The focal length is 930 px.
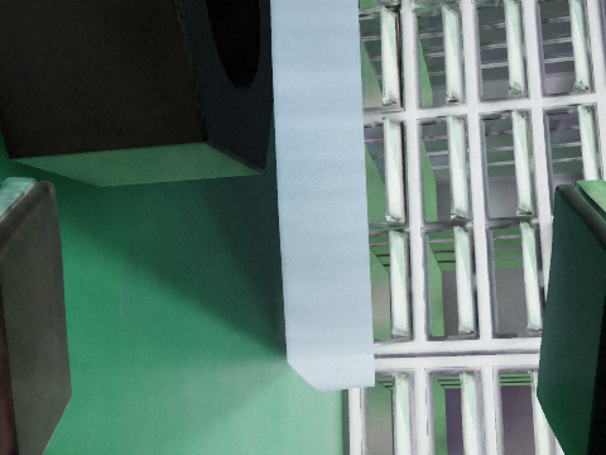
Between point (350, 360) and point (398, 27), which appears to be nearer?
point (350, 360)

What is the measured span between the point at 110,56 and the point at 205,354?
0.169 meters

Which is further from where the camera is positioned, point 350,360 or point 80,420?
point 80,420

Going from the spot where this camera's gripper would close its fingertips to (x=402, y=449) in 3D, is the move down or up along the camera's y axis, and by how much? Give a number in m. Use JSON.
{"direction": "down", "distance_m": 0.130}

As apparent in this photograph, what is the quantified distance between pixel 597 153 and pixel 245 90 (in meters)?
0.426

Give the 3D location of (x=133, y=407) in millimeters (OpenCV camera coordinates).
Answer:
(-51, 54, 279)

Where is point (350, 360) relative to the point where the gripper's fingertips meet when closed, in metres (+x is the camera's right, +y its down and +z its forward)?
(0.007, 0.012, 0.026)

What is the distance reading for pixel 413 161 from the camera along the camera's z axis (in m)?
0.636

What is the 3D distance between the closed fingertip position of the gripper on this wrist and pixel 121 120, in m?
0.109

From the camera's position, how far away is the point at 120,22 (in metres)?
0.197

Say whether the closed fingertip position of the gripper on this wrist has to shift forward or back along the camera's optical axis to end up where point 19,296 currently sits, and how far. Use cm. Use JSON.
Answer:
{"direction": "back", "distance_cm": 2.0}

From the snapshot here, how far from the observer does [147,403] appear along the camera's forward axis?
29.0cm

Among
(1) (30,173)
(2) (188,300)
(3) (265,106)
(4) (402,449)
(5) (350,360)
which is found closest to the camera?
(5) (350,360)

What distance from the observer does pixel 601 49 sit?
0.626 meters

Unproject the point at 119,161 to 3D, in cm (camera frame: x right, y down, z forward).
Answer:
(-4.4, -1.6, 22.4)

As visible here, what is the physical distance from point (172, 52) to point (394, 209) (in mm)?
429

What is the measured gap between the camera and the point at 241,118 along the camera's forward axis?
23.4 cm

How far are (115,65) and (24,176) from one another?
0.042 m

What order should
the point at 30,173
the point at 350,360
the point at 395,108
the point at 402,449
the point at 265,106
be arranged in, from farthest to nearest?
the point at 395,108, the point at 402,449, the point at 265,106, the point at 30,173, the point at 350,360

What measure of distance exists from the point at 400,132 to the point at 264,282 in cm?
23.8

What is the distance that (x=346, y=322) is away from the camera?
0.137m

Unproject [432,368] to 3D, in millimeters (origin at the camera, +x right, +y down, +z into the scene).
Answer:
(83, 90, 595)

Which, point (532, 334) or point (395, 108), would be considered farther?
point (395, 108)

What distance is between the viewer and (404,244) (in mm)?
623

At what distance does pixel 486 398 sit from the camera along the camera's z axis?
58.2cm

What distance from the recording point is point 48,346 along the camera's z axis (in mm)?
100
